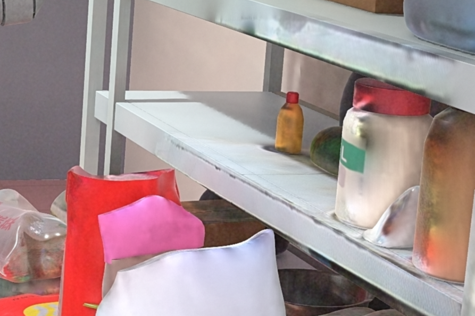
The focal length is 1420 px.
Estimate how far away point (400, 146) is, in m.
2.698
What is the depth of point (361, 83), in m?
2.741
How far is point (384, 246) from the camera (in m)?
2.623
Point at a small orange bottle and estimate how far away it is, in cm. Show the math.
Pixel: (290, 114)
Edge pixels: (287, 153), (291, 103)
Size in the image = sqrt((291 - 287)^2 + (153 - 103)^2) = 50 px
Actual size ≈ 12.0 cm
Distance = focal length * actual size / size in the image = 1420 * 12.0 / 50 = 340.8 cm
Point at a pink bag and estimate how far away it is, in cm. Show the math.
Pixel: (149, 229)
Edge pixels: (145, 196), (156, 253)
Size in the image = sqrt((156 - 145)^2 + (253 - 196)^2) = 58 px
Actual size ≈ 12.0 cm
Distance = focal length * actual size / size in the image = 1420 * 12.0 / 58 = 293.8 cm
